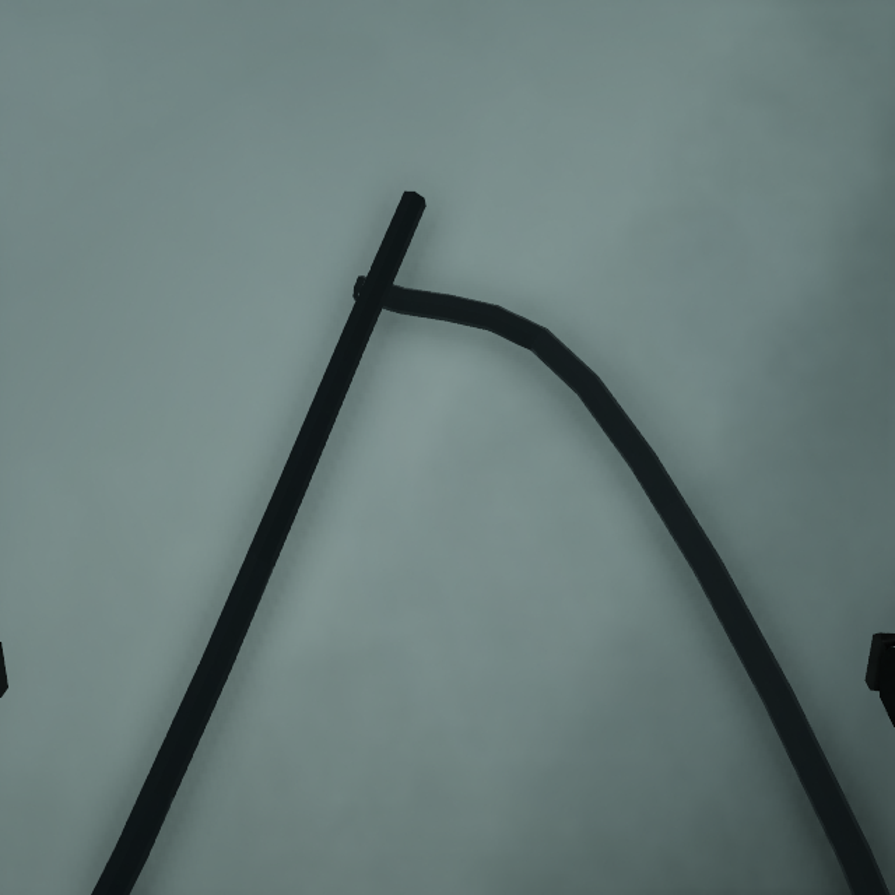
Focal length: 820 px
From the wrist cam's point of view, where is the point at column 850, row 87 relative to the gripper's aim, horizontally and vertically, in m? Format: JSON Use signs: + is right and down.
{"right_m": 0.096, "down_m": -0.072}
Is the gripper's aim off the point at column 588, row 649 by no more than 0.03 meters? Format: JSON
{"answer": false}
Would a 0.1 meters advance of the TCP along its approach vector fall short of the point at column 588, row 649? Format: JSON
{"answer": false}
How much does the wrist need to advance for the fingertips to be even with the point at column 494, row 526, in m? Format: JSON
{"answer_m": 0.079}
